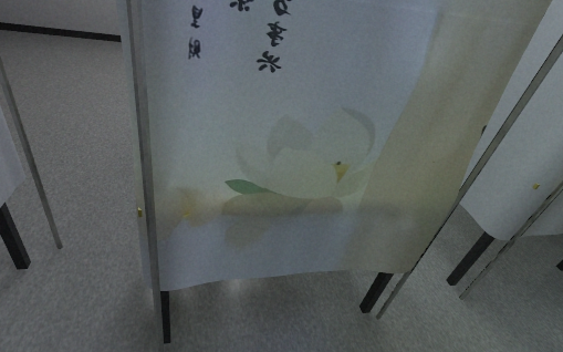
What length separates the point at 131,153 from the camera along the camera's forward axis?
2.17 meters

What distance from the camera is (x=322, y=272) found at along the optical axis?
5.414 feet

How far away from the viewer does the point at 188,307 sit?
53.84 inches

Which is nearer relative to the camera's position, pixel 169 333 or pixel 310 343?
pixel 169 333

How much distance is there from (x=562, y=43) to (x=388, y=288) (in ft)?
4.19

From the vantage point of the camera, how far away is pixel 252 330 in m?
1.34

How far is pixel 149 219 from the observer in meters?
0.72

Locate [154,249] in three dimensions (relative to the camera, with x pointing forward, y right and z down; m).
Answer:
(0.782, -0.316, 0.183)

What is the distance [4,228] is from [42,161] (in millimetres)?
875

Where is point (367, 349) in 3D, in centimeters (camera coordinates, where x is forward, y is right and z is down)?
(136.5, 37.5, 75.3)

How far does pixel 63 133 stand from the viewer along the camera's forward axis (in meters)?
2.21

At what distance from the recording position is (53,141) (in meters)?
2.12

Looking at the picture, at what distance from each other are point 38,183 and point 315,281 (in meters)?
1.30

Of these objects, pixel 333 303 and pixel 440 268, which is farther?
pixel 440 268

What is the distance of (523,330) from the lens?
5.232ft

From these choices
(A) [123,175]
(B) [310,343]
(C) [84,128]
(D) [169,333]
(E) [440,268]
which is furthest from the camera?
(C) [84,128]

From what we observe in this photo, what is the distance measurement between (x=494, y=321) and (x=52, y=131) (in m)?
2.96

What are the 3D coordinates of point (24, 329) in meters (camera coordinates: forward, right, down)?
(1.182, -0.964, 0.576)

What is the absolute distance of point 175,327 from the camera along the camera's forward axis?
129.0 cm

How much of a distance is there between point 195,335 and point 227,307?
0.18 metres

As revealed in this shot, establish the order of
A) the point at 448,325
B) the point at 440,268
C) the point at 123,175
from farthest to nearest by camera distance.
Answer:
1. the point at 123,175
2. the point at 440,268
3. the point at 448,325

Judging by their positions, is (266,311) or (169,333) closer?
(169,333)

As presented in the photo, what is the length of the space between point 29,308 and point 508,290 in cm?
236.3
